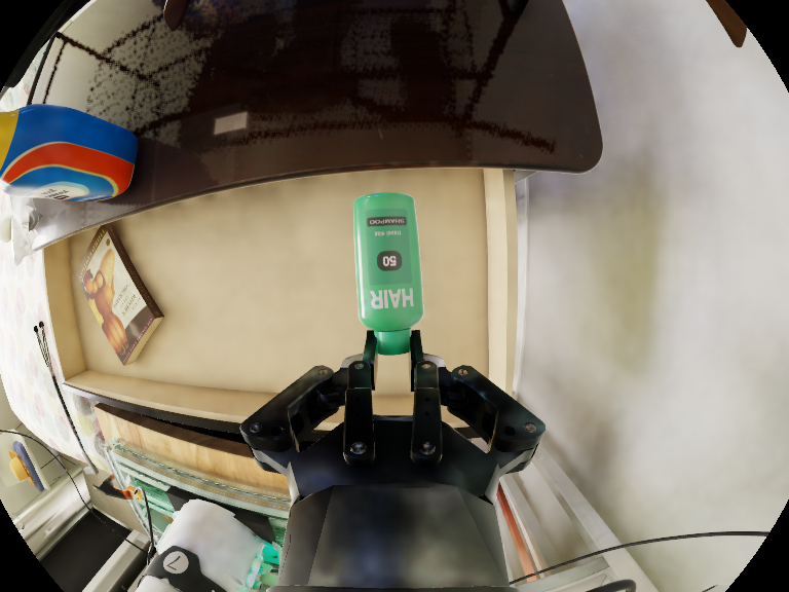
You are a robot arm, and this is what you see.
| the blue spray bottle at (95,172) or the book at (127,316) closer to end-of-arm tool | The blue spray bottle |
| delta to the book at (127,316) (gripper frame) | Left 0.403 m, down 0.054 m and forward 0.125 m |
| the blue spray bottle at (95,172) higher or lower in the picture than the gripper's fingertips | Higher |
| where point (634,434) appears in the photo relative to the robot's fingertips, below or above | Below |
